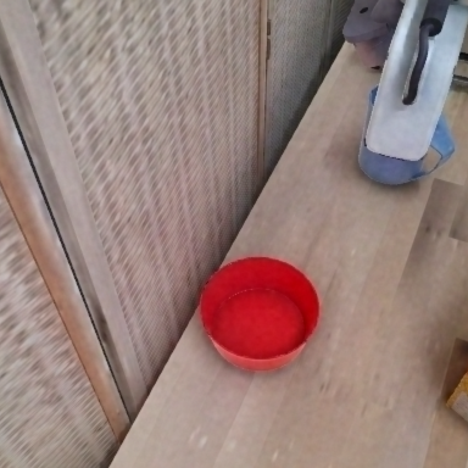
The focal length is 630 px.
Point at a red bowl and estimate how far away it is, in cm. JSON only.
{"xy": [244, 323], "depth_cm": 65.1}
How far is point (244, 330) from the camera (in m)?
0.65
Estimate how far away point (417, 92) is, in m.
0.33
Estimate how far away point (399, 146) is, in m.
0.36
